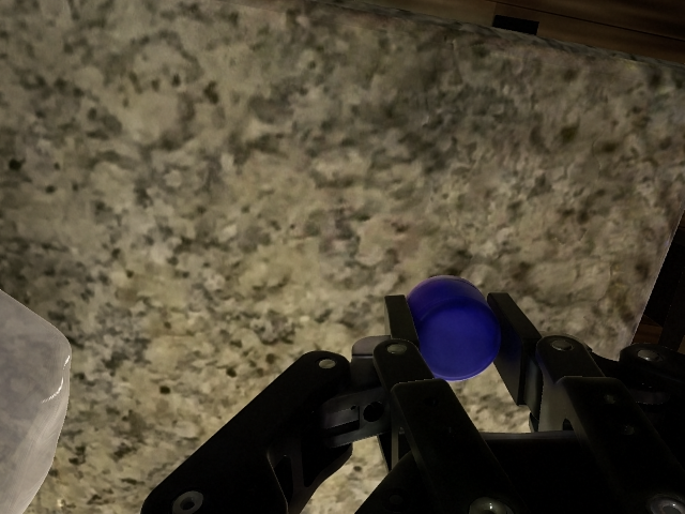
What distance is pixel x=335, y=364 from the camera at? Answer in a sentence.

Pixel x=335, y=364 has a depth from the camera of 11.6cm.

I need to know which is nearer the camera, pixel x=363, y=377 or pixel x=575, y=333. Answer in a sentence.

Of the two, pixel x=363, y=377 and pixel x=575, y=333, the one nearest the camera is pixel x=363, y=377.

Which is the closer of the two, pixel x=202, y=293 or pixel x=273, y=74? Answer in a sentence.

Depth-wise, of pixel x=202, y=293 and pixel x=273, y=74, the nearer is pixel x=273, y=74.

